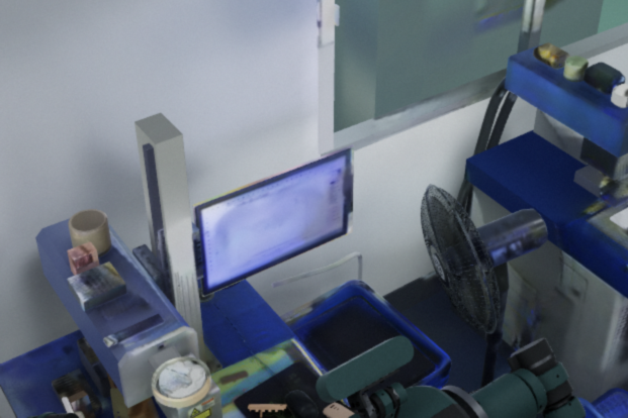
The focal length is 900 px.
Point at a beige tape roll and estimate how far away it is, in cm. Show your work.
Position in the image: (87, 227)
Endpoints: (70, 236), (108, 230)
Size in pixels = √((108 − 70)² + (236 − 230)²) = 38 px
True size ≈ 8.2 cm
Depth = focal length × true size ÷ size in pixels = 900 × 8.2 ÷ 38 = 194.2 cm
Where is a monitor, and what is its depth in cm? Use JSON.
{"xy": [270, 237], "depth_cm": 220.6}
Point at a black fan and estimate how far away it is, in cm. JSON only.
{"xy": [459, 248], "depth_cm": 232.4}
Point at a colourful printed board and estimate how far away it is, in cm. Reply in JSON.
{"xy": [241, 376], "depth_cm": 223.7}
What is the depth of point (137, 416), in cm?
211.3
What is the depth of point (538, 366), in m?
1.63
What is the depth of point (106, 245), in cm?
203.4
